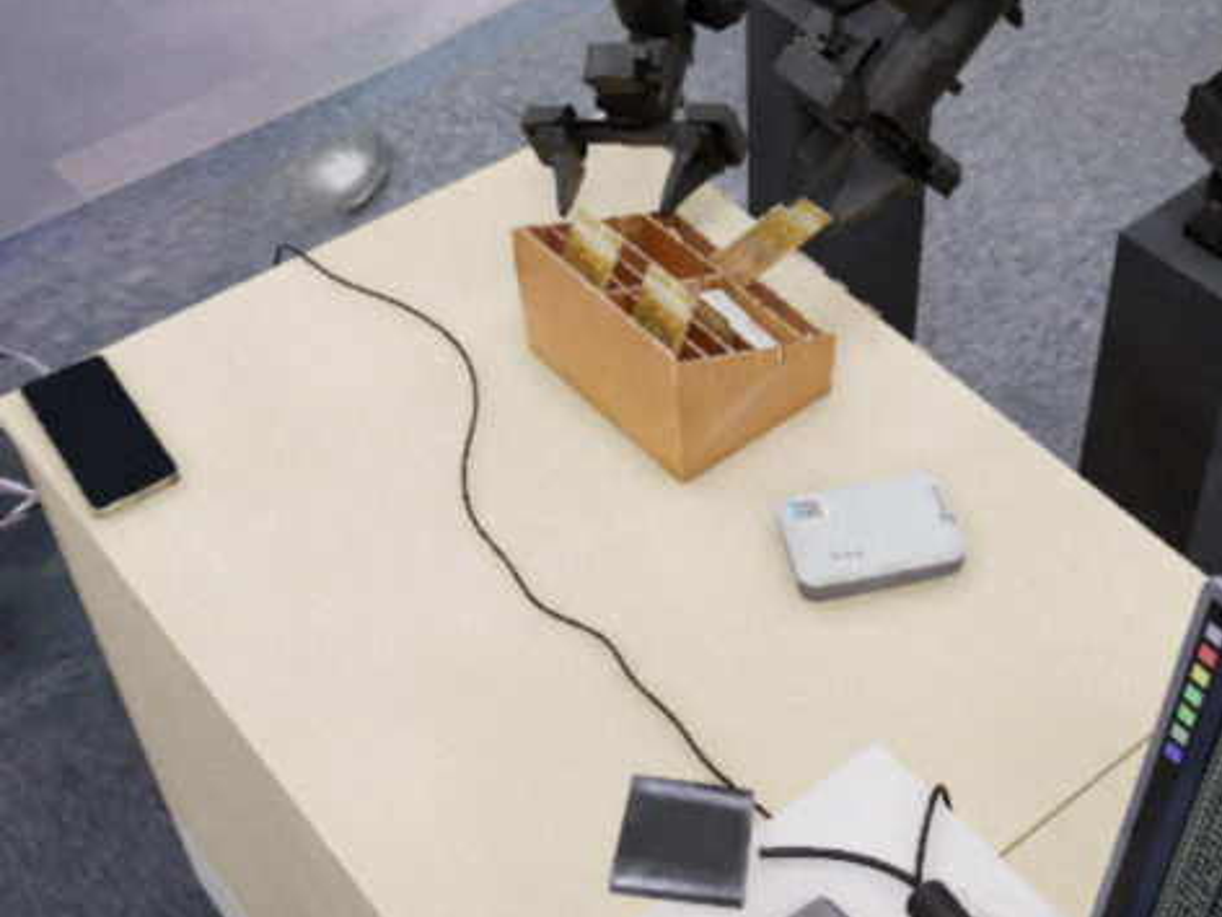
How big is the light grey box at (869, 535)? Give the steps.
Real size ~ 12.8 cm
Edges: (784, 553), (954, 519)
Size in the image = sqrt((954 - 784)**2 + (553 - 519)**2) = 173 px
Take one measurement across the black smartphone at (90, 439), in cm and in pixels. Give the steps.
Real size ~ 6.9 cm
Edges: (59, 458), (139, 410)
Size in the image = sqrt((139 - 59)**2 + (458 - 410)**2) = 93 px
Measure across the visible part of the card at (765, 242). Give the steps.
Real size ~ 8.5 cm
Edges: (725, 273), (815, 205)
Size in the image = sqrt((815 - 725)**2 + (273 - 205)**2) = 113 px
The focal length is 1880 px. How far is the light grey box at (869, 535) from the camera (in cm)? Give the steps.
Distance = focal length * real size / size in the image = 1880 * 12.8 / 173 = 139.1 cm
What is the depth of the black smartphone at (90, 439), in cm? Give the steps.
Distance = focal length * real size / size in the image = 1880 * 6.9 / 93 = 139.5 cm
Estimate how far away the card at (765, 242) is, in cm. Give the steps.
Distance = focal length * real size / size in the image = 1880 * 8.5 / 113 = 141.4 cm
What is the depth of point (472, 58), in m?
3.06
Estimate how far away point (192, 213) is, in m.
2.76
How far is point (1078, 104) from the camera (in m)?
3.00
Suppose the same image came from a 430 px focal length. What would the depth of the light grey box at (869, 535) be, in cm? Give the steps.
Distance = focal length * real size / size in the image = 430 * 12.8 / 173 = 31.8 cm
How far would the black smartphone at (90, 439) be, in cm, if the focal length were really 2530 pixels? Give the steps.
Distance = focal length * real size / size in the image = 2530 * 6.9 / 93 = 187.7 cm
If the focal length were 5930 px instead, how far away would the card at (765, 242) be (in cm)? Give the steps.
Distance = focal length * real size / size in the image = 5930 * 8.5 / 113 = 446.1 cm
